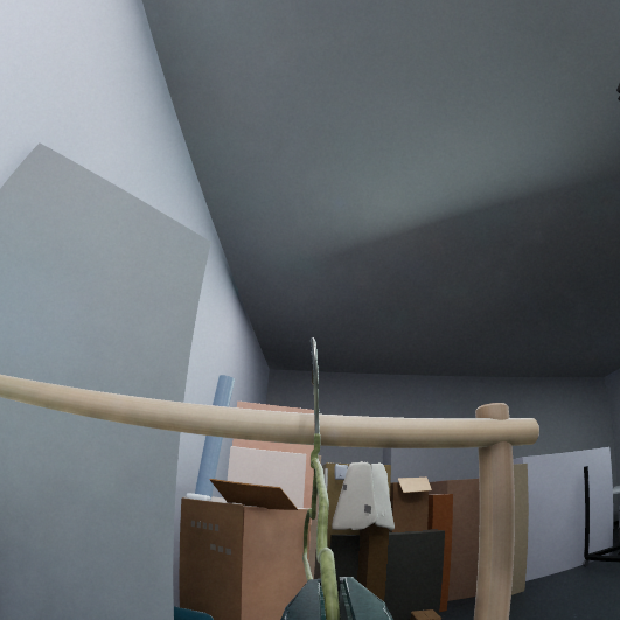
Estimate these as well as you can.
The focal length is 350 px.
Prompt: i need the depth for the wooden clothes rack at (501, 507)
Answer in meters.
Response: Approximately 0.214 m.

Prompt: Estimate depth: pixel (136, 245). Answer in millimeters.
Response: 913 mm or so.

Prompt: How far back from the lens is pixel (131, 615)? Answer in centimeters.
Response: That's 51.2 cm.

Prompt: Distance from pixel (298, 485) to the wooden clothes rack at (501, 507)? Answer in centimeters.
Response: Around 150.7 cm, point to point.

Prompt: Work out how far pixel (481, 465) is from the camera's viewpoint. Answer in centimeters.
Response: It's about 24.5 cm away.

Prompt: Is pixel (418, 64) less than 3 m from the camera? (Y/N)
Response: Y.

